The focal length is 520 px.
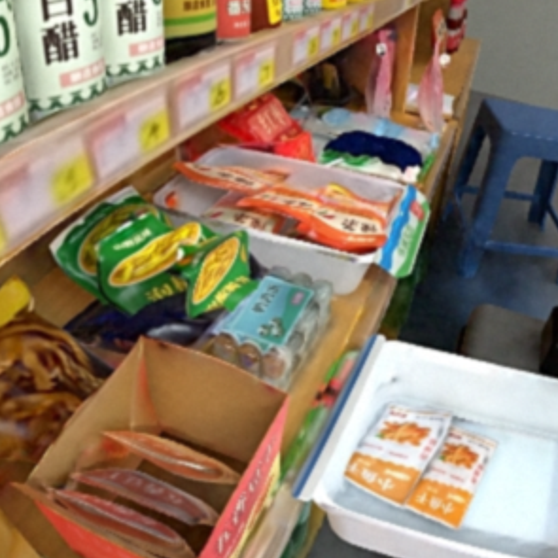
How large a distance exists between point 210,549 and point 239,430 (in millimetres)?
140

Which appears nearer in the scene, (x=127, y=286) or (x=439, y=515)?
(x=439, y=515)

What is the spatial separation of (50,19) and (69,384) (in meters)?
0.351

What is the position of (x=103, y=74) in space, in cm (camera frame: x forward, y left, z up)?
(26.8, 9.9, 11.4)

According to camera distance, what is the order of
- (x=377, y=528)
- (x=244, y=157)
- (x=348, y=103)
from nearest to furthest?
(x=377, y=528), (x=244, y=157), (x=348, y=103)

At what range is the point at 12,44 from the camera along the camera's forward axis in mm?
206

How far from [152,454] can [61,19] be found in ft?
0.935

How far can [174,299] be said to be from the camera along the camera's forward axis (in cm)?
55.0

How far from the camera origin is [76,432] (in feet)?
1.163

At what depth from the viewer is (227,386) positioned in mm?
406

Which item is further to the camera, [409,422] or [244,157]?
[244,157]

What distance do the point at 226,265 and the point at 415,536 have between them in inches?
12.81

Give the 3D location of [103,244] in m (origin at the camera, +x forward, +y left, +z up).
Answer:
(0.513, 0.179, 0.034)

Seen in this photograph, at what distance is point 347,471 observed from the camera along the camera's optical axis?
493mm

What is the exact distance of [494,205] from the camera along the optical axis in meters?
1.337

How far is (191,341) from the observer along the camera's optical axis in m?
0.533

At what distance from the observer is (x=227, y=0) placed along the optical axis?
36.9cm
